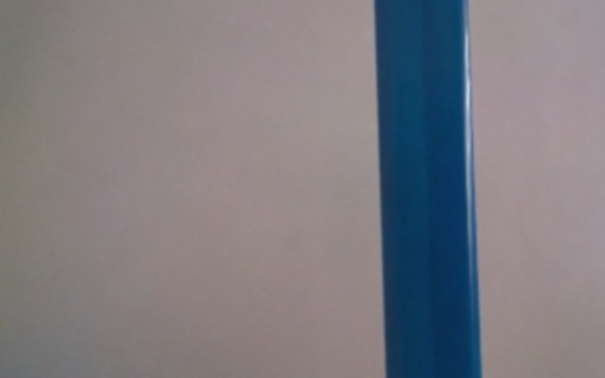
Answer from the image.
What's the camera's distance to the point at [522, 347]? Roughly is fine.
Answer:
61 cm
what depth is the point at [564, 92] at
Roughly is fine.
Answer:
61 cm
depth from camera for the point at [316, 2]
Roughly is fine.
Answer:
62 cm
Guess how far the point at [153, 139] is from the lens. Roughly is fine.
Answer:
64 cm
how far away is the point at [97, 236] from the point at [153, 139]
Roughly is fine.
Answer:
7 cm
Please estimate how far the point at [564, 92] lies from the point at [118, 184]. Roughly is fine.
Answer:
28 cm
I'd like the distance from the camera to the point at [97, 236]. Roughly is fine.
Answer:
65 cm
